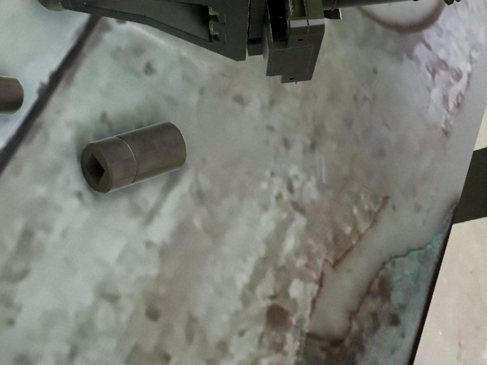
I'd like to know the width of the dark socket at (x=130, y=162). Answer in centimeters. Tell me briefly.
Something like 2.2cm.
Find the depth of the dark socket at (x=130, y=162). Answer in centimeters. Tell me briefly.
37.5cm, roughly.
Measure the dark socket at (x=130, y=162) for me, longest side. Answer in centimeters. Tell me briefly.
It's about 4.7cm long.
